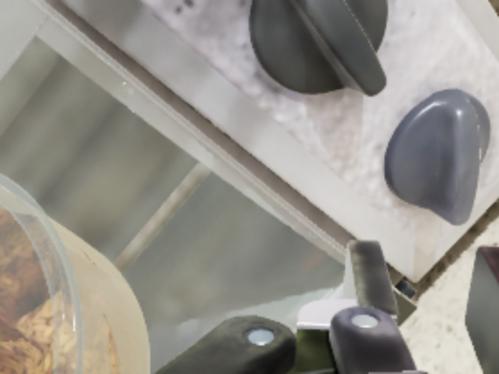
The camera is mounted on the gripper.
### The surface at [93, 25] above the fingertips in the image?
yes

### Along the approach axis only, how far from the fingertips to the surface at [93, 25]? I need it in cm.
2.7 cm

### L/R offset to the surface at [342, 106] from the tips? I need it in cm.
left by 1.8 cm

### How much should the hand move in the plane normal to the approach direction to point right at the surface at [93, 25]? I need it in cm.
left by 8.0 cm; up by 5.5 cm

